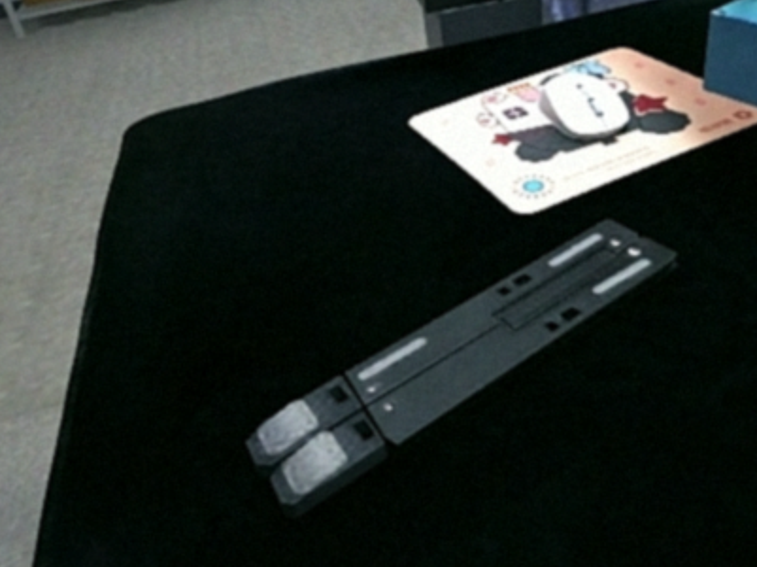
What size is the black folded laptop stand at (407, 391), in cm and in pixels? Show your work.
True size: about 27.9 cm
Edge pixels: (265, 478), (656, 242)
Size in pixels = sqrt((656 - 265)^2 + (478 - 242)^2) = 457 px
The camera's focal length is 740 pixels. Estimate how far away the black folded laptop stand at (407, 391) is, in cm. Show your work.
Depth = focal length * true size / size in pixels = 740 * 27.9 / 457 = 45.2 cm
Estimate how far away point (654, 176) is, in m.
0.576
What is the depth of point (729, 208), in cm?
52.9
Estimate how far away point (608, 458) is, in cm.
36.9
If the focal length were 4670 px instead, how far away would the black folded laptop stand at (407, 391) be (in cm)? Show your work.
Depth = focal length * true size / size in pixels = 4670 * 27.9 / 457 = 285.1 cm
